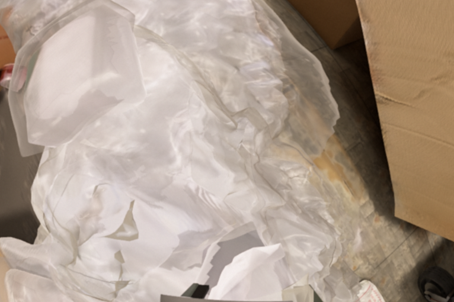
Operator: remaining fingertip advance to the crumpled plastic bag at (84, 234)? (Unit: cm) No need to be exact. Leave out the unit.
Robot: 2
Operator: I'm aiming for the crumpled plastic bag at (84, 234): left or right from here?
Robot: left
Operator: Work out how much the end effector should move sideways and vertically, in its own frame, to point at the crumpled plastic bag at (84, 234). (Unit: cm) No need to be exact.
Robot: 16 to the left and 3 up
